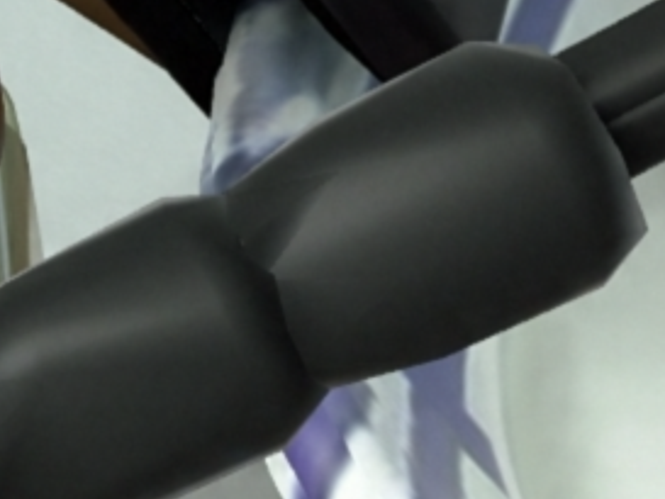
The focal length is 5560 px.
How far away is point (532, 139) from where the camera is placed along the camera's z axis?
0.673 feet

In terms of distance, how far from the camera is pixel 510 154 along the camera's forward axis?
0.205m

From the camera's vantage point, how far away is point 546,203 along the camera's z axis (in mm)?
205

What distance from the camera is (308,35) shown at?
0.436 metres

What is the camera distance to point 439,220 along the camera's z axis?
0.205m

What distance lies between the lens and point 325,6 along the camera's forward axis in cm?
42.9

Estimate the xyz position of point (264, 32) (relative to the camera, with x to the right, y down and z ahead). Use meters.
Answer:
(-0.005, -0.017, 0.434)

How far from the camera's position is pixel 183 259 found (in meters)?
0.205

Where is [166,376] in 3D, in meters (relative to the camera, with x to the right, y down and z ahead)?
(-0.006, 0.005, 0.204)

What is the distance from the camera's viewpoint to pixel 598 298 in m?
0.467

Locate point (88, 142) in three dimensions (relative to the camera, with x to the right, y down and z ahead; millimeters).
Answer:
(-30, -13, 683)

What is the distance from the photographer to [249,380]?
205mm
